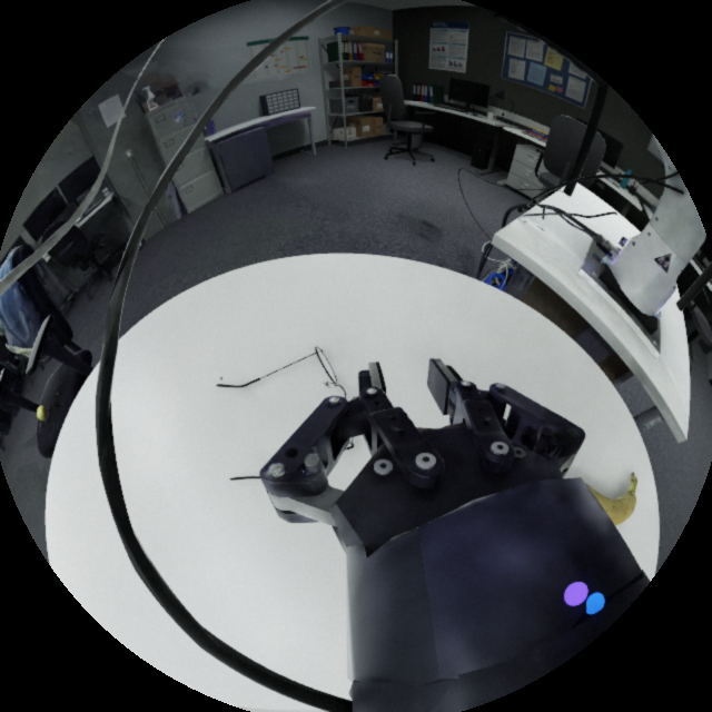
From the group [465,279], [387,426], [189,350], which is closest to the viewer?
[387,426]

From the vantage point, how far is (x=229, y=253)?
1610mm

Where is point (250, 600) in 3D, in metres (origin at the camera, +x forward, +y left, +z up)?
(0.172, 0.116, -0.269)

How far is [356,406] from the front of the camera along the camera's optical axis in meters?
0.122

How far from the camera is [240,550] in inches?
8.03

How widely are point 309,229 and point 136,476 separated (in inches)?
70.44

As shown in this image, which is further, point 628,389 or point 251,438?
point 628,389

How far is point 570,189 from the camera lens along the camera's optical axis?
517 millimetres

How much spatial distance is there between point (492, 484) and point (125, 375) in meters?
0.508

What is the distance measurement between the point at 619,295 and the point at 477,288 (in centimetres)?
32.5

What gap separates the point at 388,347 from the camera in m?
0.319

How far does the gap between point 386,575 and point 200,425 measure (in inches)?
12.50

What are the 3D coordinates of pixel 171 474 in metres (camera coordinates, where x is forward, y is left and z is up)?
(0.243, 0.235, -0.151)

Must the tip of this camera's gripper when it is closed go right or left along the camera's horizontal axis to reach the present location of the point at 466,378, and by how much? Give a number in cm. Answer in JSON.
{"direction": "right", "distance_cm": 10.4}

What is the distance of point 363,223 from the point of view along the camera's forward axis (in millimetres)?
1675

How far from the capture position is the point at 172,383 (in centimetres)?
30.5

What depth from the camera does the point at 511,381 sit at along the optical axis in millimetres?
289

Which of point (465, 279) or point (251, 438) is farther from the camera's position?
point (465, 279)

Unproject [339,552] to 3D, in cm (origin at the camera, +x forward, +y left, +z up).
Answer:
(20.6, 1.6, -20.0)

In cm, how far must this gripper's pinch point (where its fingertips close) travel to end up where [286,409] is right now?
16.8

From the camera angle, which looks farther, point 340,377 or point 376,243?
point 376,243

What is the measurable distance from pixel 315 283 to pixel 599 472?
511 millimetres

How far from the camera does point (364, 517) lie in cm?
6.1

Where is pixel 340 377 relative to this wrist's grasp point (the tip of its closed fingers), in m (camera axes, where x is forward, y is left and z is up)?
(0.131, 0.050, -0.015)

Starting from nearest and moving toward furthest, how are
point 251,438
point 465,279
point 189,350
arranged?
point 251,438
point 189,350
point 465,279

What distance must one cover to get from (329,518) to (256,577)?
0.242 m

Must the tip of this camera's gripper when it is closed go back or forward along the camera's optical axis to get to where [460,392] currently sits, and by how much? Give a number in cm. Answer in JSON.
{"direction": "back", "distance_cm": 5.5}
